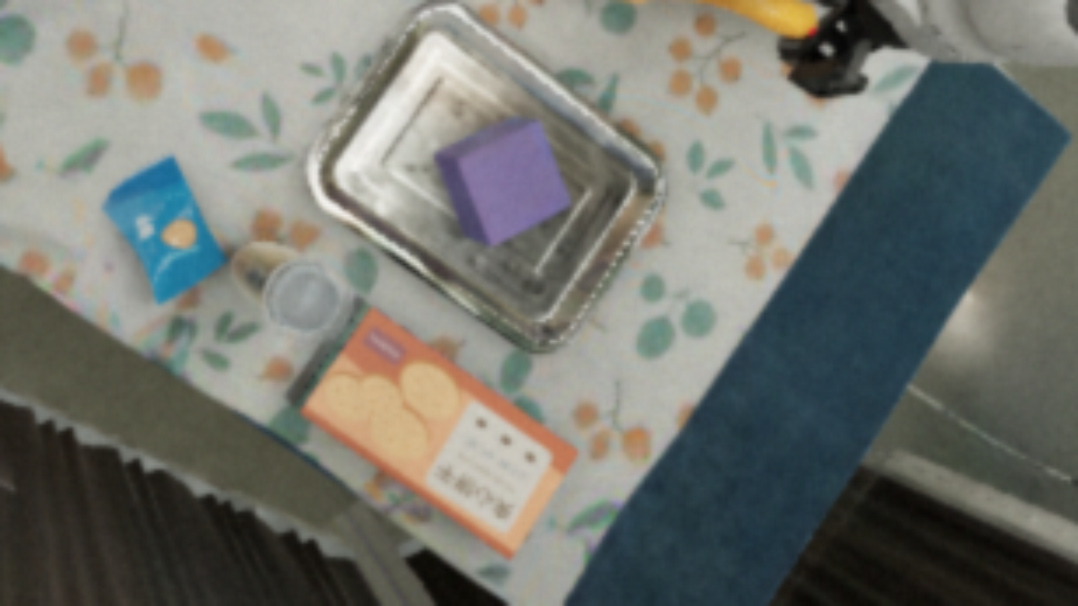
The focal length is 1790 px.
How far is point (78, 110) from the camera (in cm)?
125.8
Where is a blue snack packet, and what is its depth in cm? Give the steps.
Position in the image: (173, 246)
Edge pixels: (133, 173), (196, 283)
Size in the image = sqrt((196 - 133)^2 + (283 - 173)^2) = 127 px
True size ≈ 9.0 cm
Distance from the camera = focal length * true size / size in the image = 1790 * 9.0 / 127 = 126.9 cm
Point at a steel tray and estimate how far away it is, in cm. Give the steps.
Position in the image: (390, 141)
Edge pixels: (357, 81), (619, 269)
Size in the image = sqrt((619 - 357)^2 + (269 - 81)^2) = 322 px
True size ≈ 25.3 cm
Distance from the camera = focal length * true size / size in the image = 1790 * 25.3 / 322 = 140.6 cm
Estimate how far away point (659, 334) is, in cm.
142.9
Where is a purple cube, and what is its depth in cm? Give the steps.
Position in the image: (481, 183)
Edge pixels: (479, 133), (526, 227)
Size in the image = sqrt((526 - 479)^2 + (227 - 133)^2) = 105 px
True size ≈ 8.1 cm
Distance from the camera = focal length * true size / size in the image = 1790 * 8.1 / 105 = 138.1 cm
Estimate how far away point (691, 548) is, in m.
1.446
